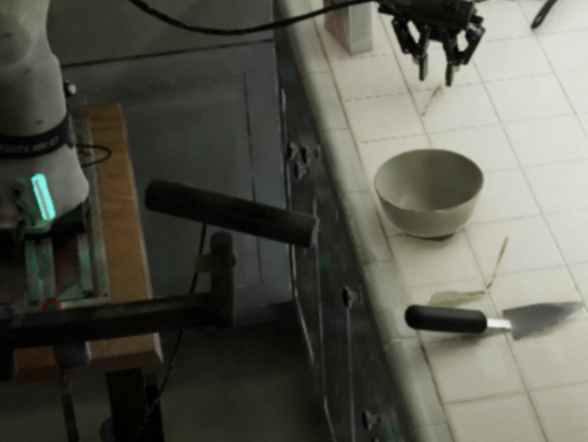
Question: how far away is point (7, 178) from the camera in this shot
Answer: about 2.51 m

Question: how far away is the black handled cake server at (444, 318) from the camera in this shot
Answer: about 2.15 m

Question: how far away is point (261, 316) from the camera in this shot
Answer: about 3.65 m

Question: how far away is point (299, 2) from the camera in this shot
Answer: about 2.85 m

